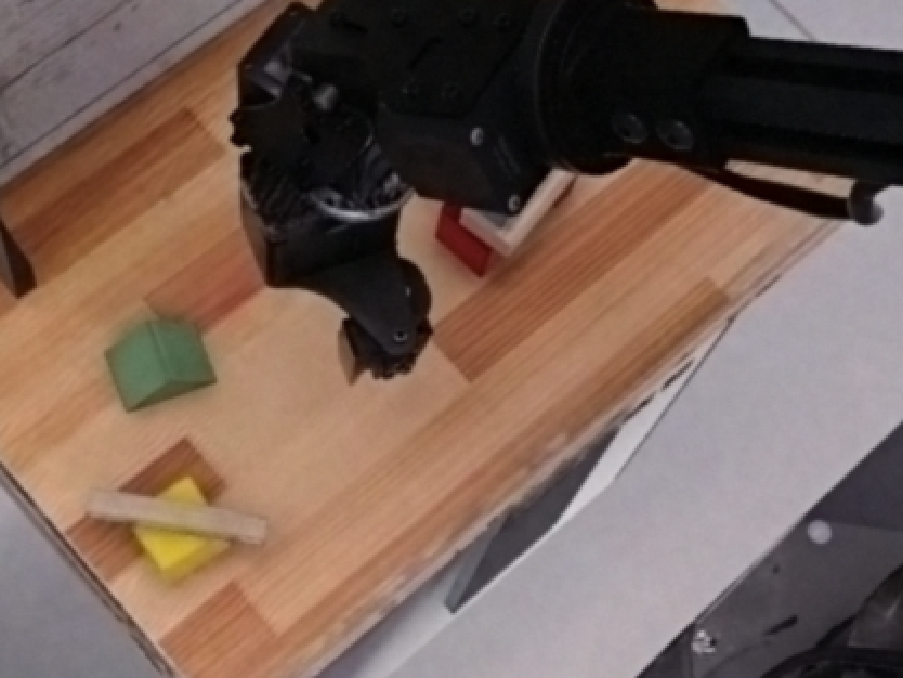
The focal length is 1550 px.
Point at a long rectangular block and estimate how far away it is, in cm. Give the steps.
Location: (187, 523)
Endpoints: (87, 501), (265, 531)
Size in pixels = sqrt((265 - 87)^2 + (531 - 501)^2) = 181 px
Actual size: about 6.9 cm
Depth = focal length * actual size / size in pixels = 1550 * 6.9 / 181 = 59.1 cm
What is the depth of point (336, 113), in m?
0.414
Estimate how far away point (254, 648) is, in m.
0.622
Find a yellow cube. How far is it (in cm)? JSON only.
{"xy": [167, 544], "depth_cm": 60.2}
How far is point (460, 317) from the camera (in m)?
0.673
